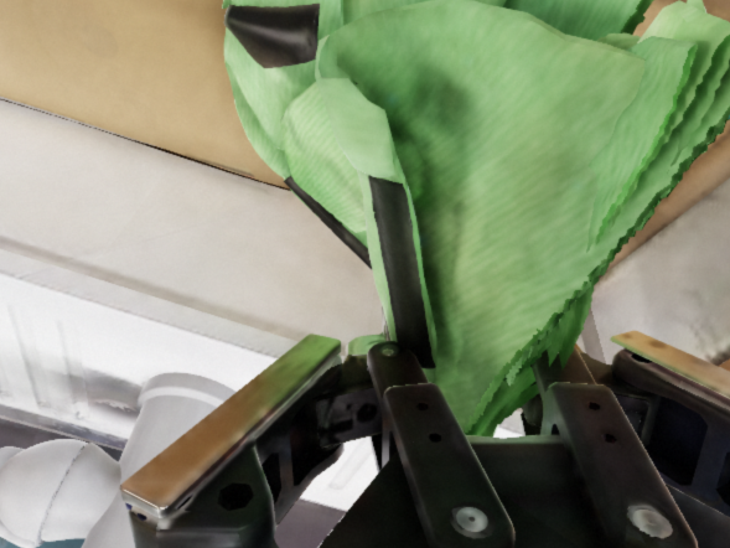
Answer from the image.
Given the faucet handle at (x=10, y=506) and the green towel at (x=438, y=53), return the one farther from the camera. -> The faucet handle
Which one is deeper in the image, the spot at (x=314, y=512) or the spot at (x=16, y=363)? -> The spot at (x=314, y=512)
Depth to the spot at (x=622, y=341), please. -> Around 121 mm
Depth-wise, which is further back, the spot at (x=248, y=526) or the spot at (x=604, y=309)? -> The spot at (x=604, y=309)
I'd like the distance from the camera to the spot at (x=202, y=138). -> Around 228 mm
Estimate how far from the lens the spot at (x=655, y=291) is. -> Around 208 mm
